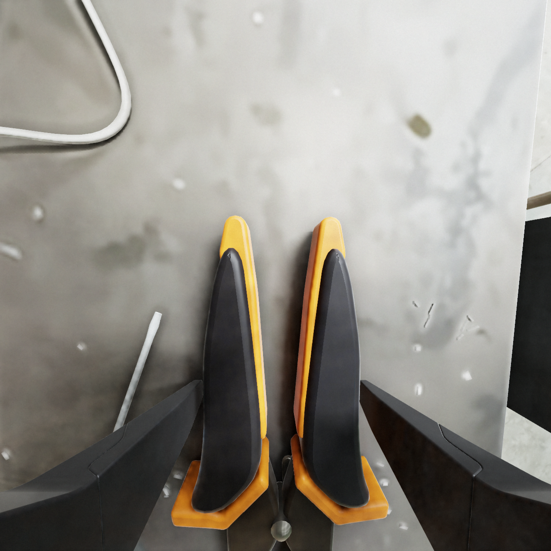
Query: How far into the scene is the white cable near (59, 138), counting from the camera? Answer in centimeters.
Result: 8.3 centimeters, roughly.
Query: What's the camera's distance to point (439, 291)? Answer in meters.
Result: Estimated at 0.098 meters.
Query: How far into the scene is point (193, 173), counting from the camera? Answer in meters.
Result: About 0.091 meters.
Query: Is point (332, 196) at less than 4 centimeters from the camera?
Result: No.
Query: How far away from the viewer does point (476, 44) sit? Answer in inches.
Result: 3.6 inches from the camera.
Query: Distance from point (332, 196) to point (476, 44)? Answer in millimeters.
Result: They're about 113 millimeters apart.
